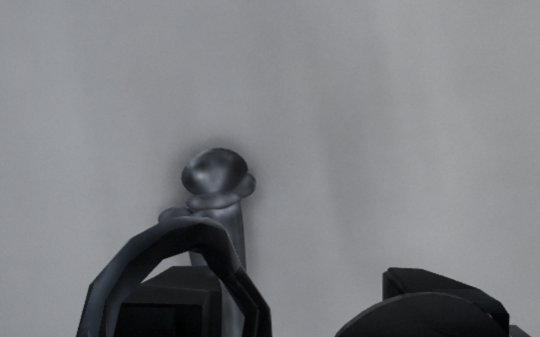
**Question:** Determine whether pixel (388, 221) is positioned farther from the camera than pixel (148, 253). Reply YES or NO.
**Answer:** YES.

**Question:** Depth reading at pixel (163, 61)? Use cm. A rough figure will do. Digits only.
**Answer:** 22

**Question:** What is the distance between the camera and pixel (455, 75)? Use cm. A rough figure will do. Digits only.
**Answer:** 22

**Question:** Where along the depth axis is pixel (229, 227), counting from the camera? Use cm. A rough figure will do. Digits only.
**Answer:** 22

